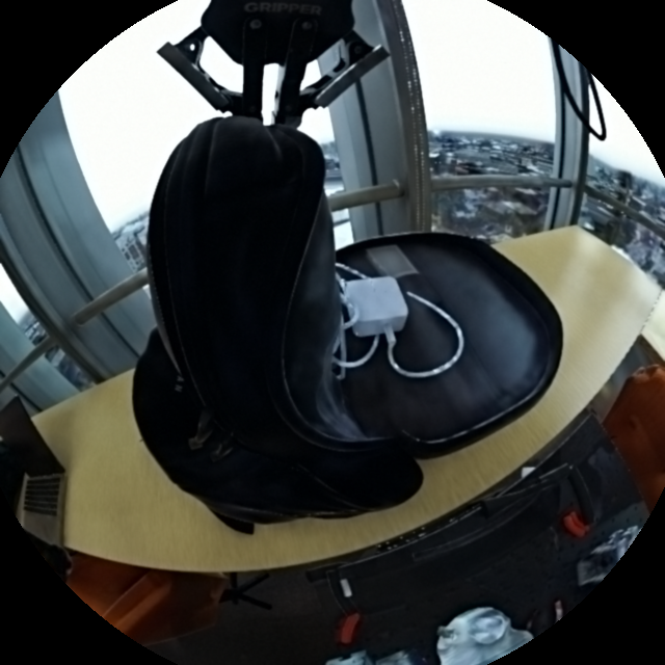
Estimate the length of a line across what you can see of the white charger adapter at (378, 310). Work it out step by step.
Physical span: about 6.0 cm
Opposite edges: (373, 278), (382, 333)
Span in pixels = sqrt((382 - 373)^2 + (333 - 278)^2) = 56 px
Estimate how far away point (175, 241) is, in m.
0.07
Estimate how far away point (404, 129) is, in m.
0.37
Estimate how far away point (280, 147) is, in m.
0.09
